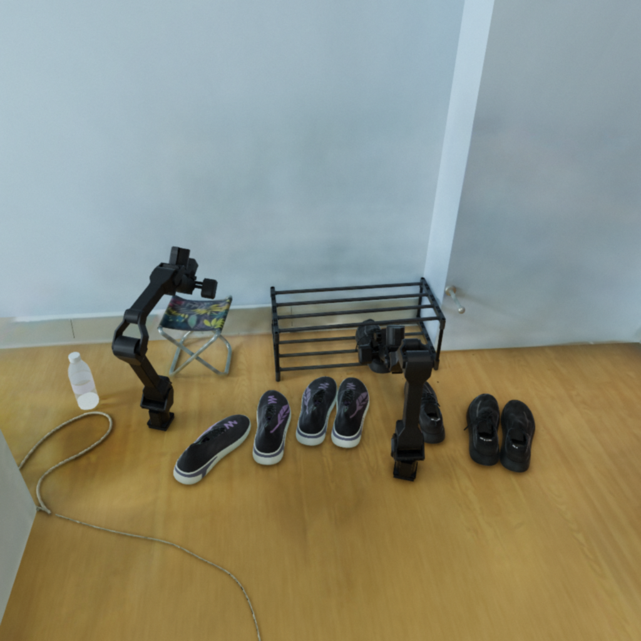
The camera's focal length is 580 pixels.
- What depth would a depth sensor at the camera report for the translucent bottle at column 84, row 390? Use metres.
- It's roughly 1.81m from the lens.
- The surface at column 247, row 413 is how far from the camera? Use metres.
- About 1.87m from the camera.
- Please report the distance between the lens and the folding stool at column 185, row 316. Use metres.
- 1.93m or so.
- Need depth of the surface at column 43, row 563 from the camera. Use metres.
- The depth is 1.44m.
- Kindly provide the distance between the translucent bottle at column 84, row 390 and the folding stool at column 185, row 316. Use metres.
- Estimated: 0.39m.
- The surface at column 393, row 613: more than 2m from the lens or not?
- Nope
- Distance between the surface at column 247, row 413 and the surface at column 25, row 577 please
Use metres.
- Roughly 0.74m.
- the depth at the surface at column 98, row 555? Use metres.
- Its depth is about 1.46m.
